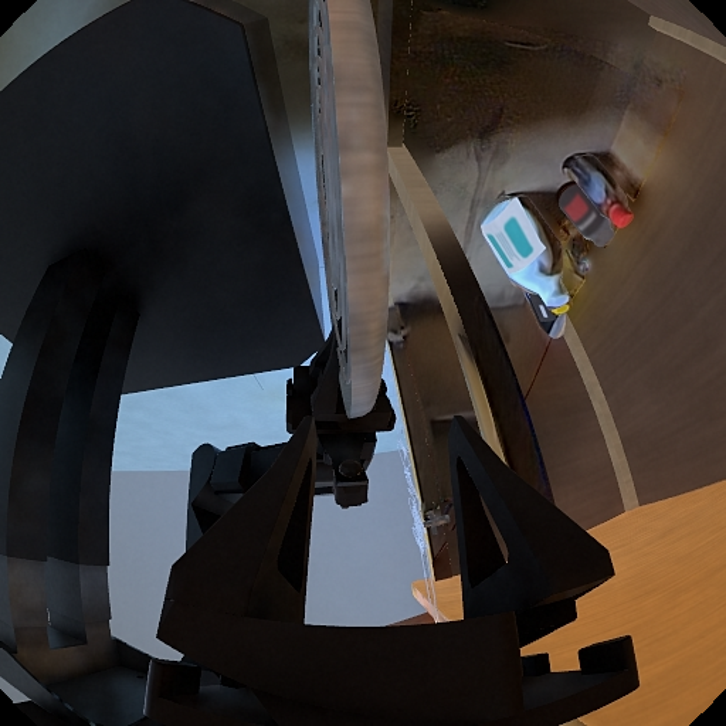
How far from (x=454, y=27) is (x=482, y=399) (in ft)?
1.487

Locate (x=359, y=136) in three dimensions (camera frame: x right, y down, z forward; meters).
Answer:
(-0.001, -0.051, 0.064)

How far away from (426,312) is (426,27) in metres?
0.545

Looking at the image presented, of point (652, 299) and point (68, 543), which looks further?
point (652, 299)

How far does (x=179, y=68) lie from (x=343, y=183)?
0.890ft

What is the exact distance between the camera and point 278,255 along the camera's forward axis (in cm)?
38.7

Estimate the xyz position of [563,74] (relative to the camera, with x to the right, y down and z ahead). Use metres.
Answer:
(0.300, -0.431, 0.304)

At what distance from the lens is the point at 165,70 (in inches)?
6.63

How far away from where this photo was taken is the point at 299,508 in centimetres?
10.7

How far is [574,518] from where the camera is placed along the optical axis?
48.7cm

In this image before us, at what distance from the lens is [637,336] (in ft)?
1.556

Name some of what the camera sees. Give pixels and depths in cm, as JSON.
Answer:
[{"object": "white plastic bottle", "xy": [535, 238], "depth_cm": 46.7}, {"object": "dark bottle", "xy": [589, 180], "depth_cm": 42.2}]

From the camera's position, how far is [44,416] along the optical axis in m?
0.221

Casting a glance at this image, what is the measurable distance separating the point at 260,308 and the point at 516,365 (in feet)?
1.662

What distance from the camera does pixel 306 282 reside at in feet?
1.433

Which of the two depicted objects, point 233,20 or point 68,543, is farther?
point 68,543

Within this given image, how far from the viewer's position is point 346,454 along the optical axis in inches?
11.22
